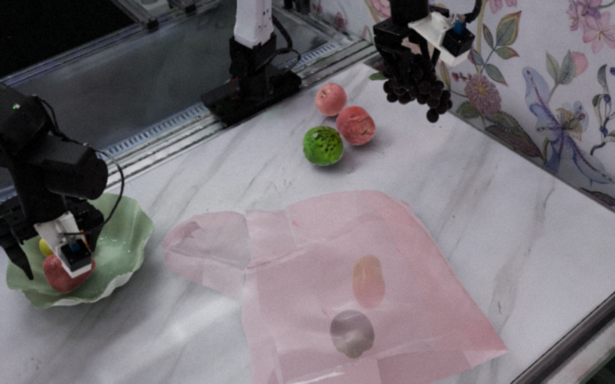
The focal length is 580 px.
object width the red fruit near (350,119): 75 millimeters.
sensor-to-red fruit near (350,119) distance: 1042 millimeters.
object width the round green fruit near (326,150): 73 millimeters.
